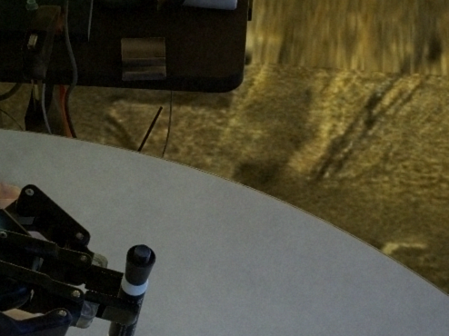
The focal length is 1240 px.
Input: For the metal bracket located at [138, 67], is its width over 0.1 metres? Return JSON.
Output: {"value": false}
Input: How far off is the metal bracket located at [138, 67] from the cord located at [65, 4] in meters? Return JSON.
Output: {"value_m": 0.10}
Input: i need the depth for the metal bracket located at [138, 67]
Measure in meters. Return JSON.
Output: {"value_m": 1.23}
